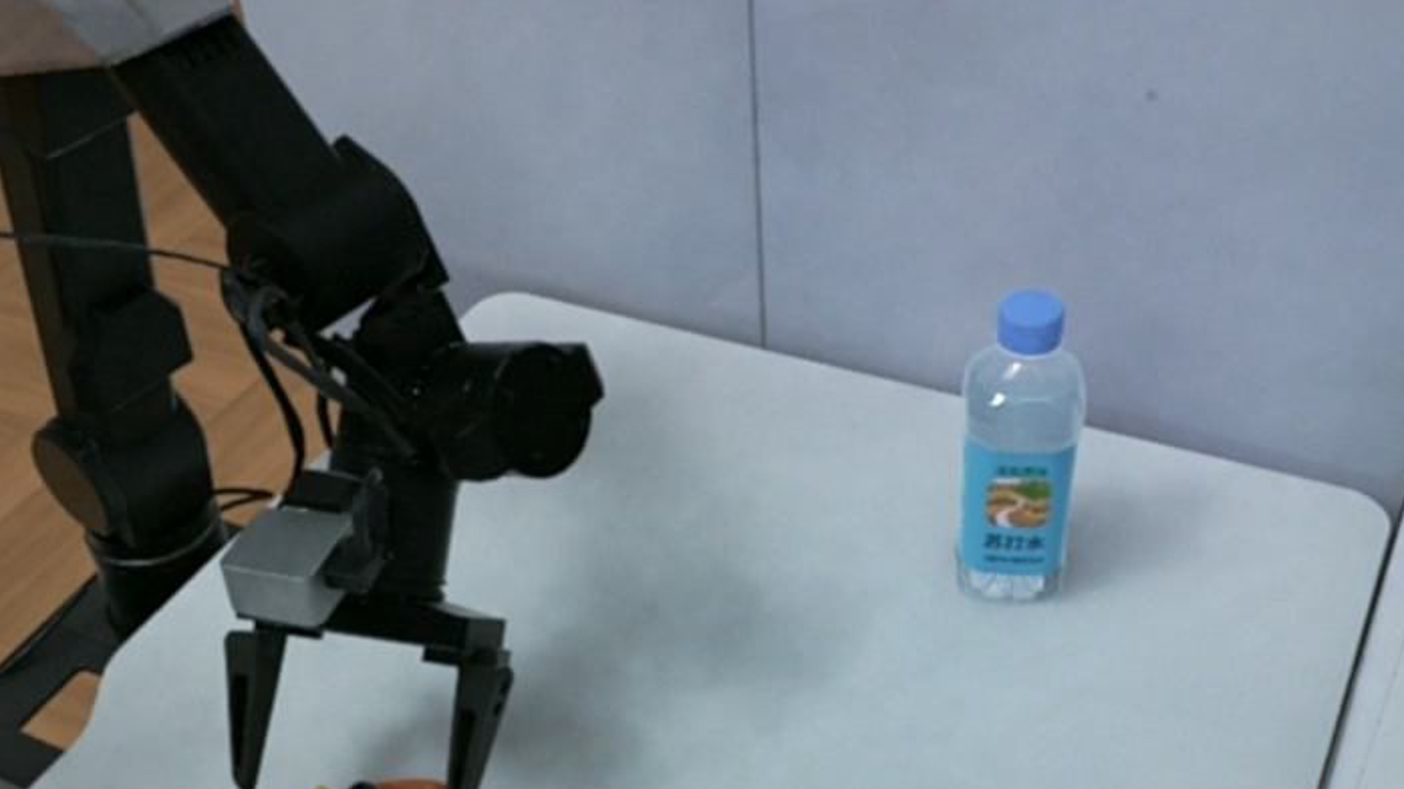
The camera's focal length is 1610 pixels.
Prompt: Tell me how wide the clear water bottle at (1040, 429) is. Tell me briefly.
Response: Best guess: 5.5 cm.

Prompt: Give me the range from the camera to the clear water bottle at (1040, 429). Tell me briefly.
Response: I'd estimate 77.0 cm.

